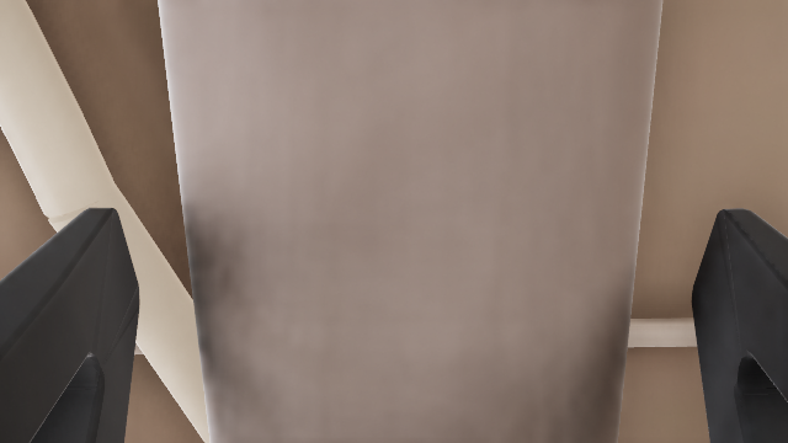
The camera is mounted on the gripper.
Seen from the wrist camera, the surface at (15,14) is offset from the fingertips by 4.6 centimeters left.
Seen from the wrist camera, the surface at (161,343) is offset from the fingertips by 3.3 centimeters left.
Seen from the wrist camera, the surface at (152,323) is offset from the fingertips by 3.4 centimeters left.
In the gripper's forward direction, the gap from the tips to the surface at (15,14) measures 2.5 centimeters.
